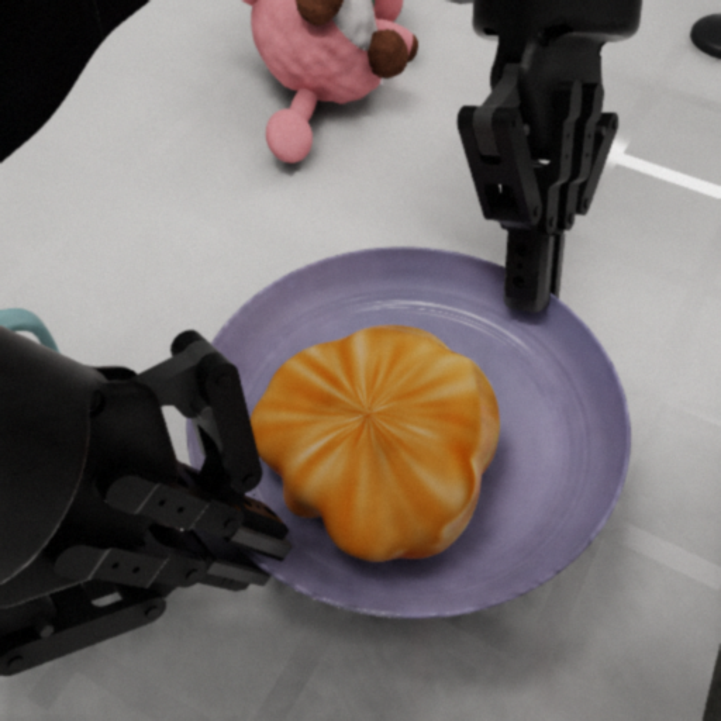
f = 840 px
At what distance from the camera does the pink doll at (324, 35) appear?
Options: 21.7 inches | 36.4 inches | 12.9 inches | 61.0 inches
21.7 inches
So how far away from us is the surface at (663, 592) in this picture?
Options: 15.4 inches | 32.4 inches
15.4 inches
how far away is the surface at (271, 358) from the camera in this shot
Options: 7.8 inches | 3.7 inches | 16.6 inches
16.6 inches
What's the distance from my viewpoint to the surface at (2, 280)?
Options: 20.2 inches | 41.2 inches
20.2 inches
